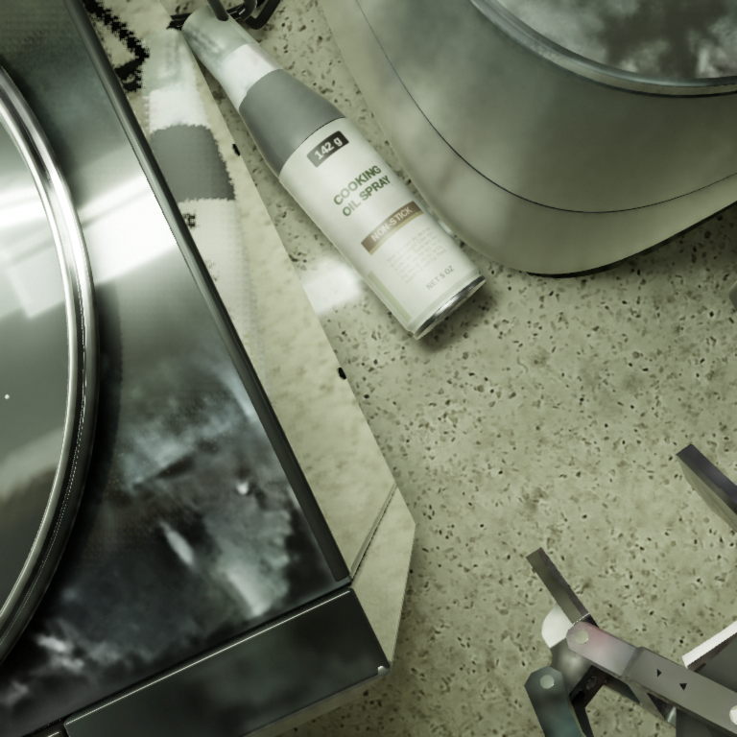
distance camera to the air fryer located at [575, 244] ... 0.416 metres
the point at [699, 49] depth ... 0.219 metres
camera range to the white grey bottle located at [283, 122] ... 0.469 metres
